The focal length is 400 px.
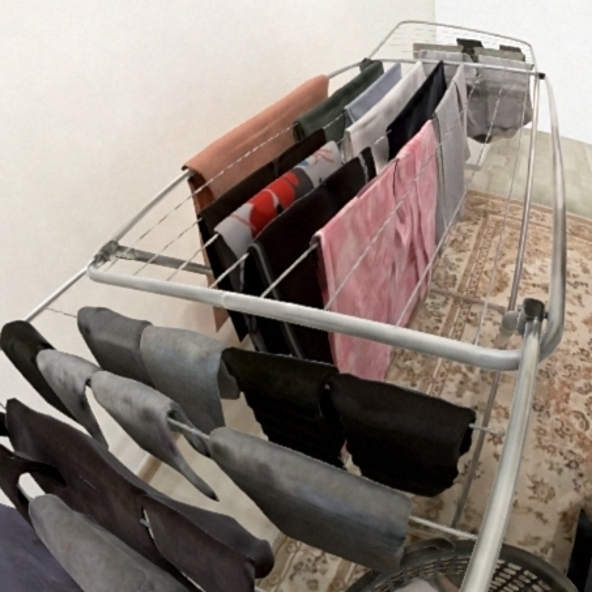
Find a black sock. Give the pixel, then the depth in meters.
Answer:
[378,425], 0.218 meters

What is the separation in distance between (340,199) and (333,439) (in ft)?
1.14

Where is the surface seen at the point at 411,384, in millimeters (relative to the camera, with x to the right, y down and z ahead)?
(329, 250, 1084)

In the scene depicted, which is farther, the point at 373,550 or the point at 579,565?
the point at 579,565

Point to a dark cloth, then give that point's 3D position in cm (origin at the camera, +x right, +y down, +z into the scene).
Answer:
(18, 463), at (-19.7, 10.2, 21.3)

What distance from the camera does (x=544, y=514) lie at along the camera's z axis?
71.6 cm

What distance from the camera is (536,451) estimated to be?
84.4 centimetres

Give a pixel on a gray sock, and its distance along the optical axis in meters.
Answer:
(115, 399), 0.257 meters

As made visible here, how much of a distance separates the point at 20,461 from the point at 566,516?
3.478 feet

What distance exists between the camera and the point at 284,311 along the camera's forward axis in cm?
31.2

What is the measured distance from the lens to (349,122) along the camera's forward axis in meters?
0.85

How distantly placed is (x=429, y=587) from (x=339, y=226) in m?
0.61

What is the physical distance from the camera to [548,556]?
0.64 meters

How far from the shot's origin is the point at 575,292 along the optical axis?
4.055 feet

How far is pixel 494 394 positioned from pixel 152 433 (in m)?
0.74

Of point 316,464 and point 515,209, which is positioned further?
point 515,209

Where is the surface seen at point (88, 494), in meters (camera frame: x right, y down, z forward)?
(-0.137, 0.118, 0.208)

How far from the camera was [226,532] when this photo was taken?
0.20 m

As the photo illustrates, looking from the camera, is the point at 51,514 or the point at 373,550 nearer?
the point at 51,514

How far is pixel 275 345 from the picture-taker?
1.751ft
